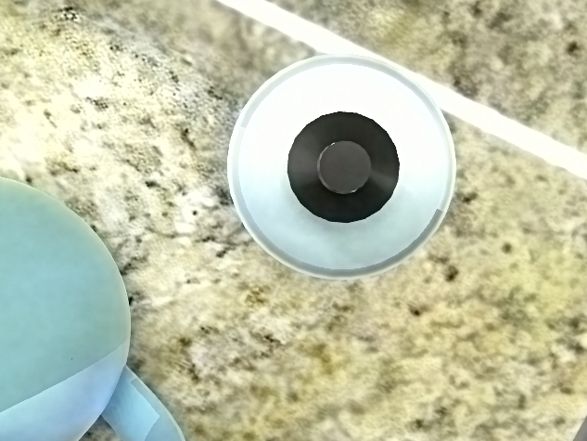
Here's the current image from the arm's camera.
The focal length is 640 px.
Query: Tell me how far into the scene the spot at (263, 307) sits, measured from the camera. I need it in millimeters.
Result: 302 millimeters from the camera.
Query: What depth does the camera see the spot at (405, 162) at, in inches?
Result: Depth: 6.6 inches.
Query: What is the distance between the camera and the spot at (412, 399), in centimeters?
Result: Roughly 30.2 centimeters.
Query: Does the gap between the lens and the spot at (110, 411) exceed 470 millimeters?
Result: no
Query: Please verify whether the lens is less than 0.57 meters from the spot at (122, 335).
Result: yes
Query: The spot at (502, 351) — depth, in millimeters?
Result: Roughly 298 millimeters from the viewpoint.
